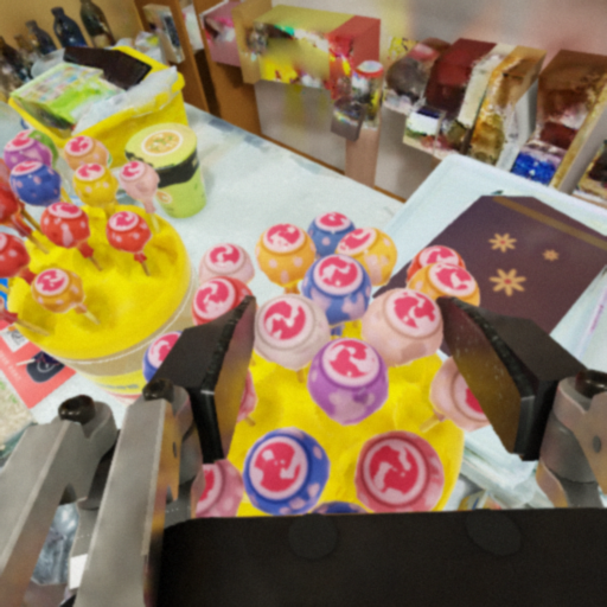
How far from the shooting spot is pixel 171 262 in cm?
29.1

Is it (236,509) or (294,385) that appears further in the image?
(294,385)

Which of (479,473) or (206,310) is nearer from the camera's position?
(206,310)

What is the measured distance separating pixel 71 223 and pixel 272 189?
496 millimetres

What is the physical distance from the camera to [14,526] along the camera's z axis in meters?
0.04

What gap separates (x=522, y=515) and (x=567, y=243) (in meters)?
0.48

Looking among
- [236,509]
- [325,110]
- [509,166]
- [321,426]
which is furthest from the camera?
[325,110]

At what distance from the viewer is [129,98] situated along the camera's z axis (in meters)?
0.65

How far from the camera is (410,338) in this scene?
0.12m

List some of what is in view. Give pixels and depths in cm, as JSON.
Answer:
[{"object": "weighing scale", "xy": [436, 204], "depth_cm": 48.2}, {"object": "bag", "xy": [158, 83], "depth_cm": 66.5}, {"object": "green block", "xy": [87, 85], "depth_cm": 66.1}, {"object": "dark flat slab", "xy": [126, 70], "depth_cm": 66.6}, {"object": "green noodle cup", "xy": [159, 149], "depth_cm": 57.2}]

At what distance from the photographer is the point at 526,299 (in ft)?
1.31

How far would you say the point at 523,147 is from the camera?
1047mm

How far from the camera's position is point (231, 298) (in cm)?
14.2

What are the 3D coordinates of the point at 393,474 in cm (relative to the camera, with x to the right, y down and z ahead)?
(2.4, 4.6, 10.6)

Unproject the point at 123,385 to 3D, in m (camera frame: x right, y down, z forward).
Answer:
(-0.152, 0.070, 0.331)

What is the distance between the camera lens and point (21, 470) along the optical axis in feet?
0.16

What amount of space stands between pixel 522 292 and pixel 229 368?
39.7cm

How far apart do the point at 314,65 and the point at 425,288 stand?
56.50 inches
